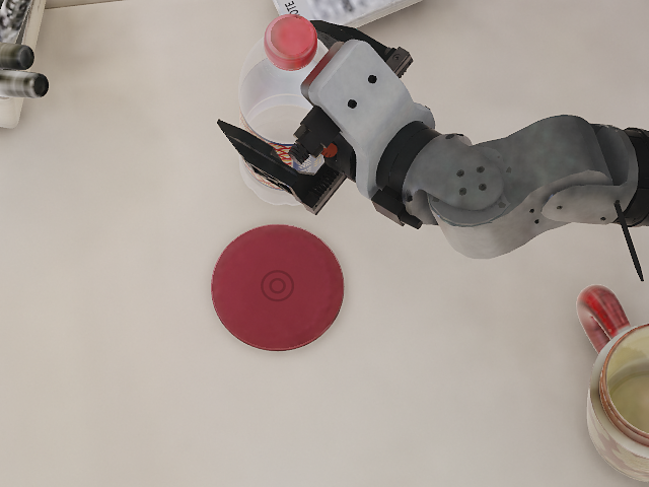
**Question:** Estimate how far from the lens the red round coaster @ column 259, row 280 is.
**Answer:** 1.72 m

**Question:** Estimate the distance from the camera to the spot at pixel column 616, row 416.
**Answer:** 1.60 m

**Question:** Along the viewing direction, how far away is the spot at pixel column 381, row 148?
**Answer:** 1.55 m

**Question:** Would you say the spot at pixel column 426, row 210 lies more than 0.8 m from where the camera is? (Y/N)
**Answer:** Y

